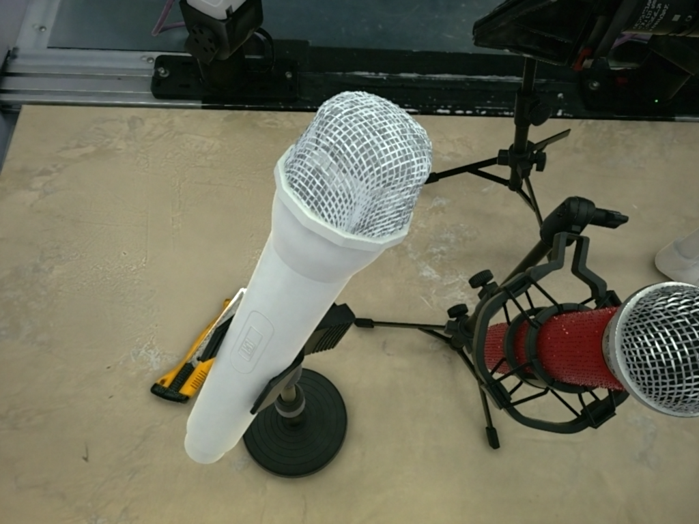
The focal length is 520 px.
sensor-to-black tripod stand at (563, 226) distance (cm) = 32
proximity winner the spot at (283, 379) vs the spot at (272, 157) = spot at (283, 379)
lens-to-spot at (201, 483) distance (cm) = 52
the spot at (436, 243) camera distance (cm) = 65
dist the black tripod stand at (563, 226) to the spot at (239, 400) (cm) = 22
depth of the spot at (239, 400) (cm) = 25
viewer distance to the spot at (104, 215) (cm) = 64
the spot at (345, 61) z distance from camera (cm) = 76
